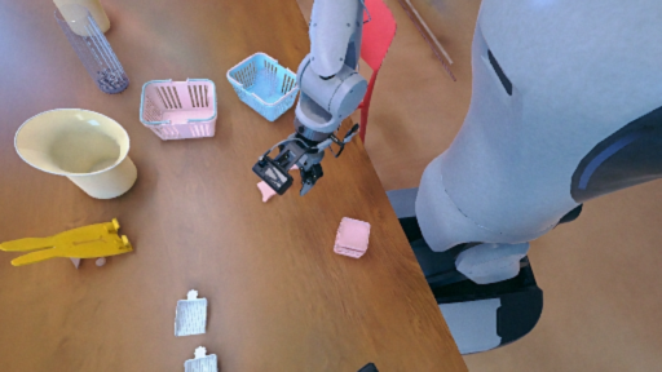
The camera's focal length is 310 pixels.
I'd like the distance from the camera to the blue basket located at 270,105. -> 0.742 m
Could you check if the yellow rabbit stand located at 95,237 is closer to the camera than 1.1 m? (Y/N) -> Y
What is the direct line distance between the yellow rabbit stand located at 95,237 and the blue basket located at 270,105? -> 0.446 m
